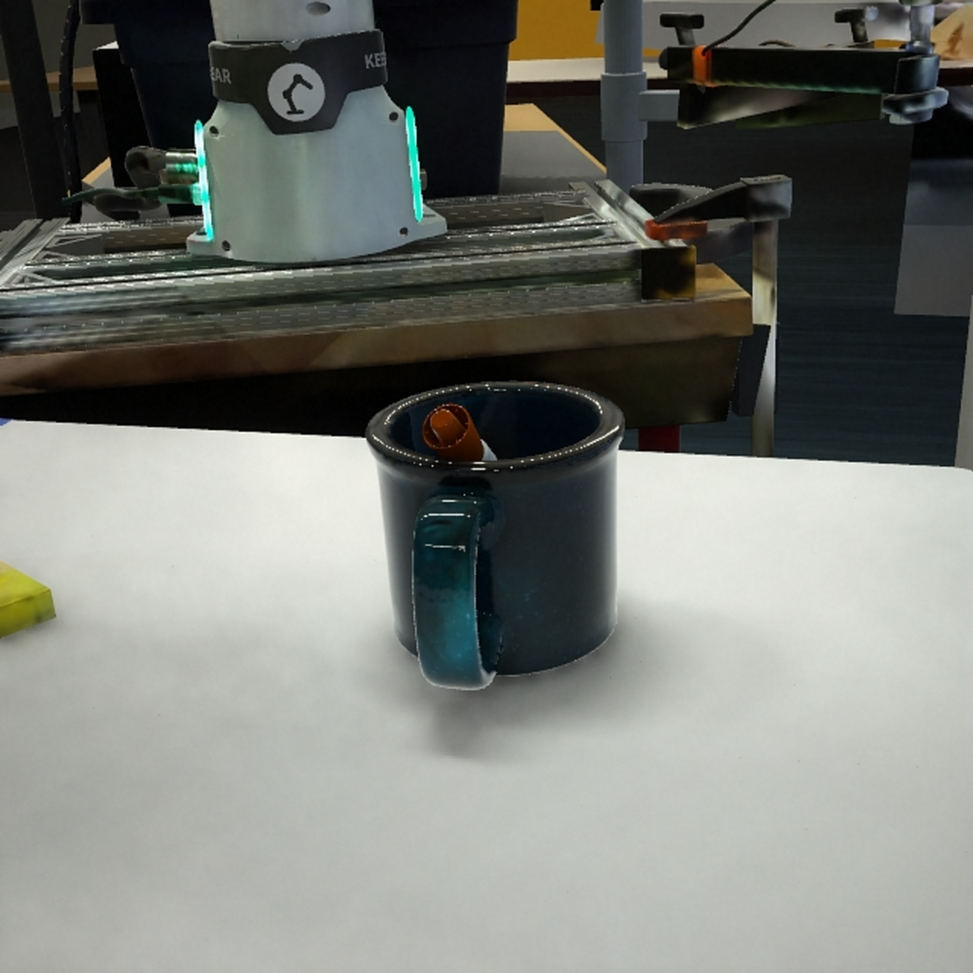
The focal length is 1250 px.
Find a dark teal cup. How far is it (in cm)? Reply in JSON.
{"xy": [455, 537], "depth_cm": 44.5}
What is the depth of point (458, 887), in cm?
38.7
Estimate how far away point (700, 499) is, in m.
0.651
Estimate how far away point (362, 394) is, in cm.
88.1
